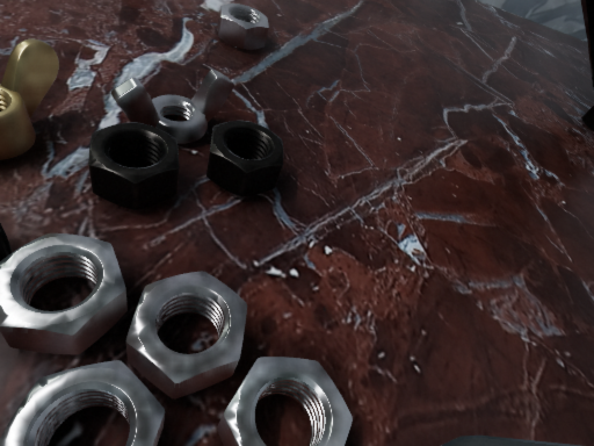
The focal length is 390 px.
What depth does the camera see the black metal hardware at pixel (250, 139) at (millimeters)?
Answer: 135 mm
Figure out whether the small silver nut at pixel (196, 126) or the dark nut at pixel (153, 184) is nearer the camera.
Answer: the dark nut
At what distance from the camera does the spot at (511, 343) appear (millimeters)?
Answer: 122 mm
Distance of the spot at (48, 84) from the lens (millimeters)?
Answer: 122 mm
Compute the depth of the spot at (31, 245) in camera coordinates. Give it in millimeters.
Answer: 85 mm
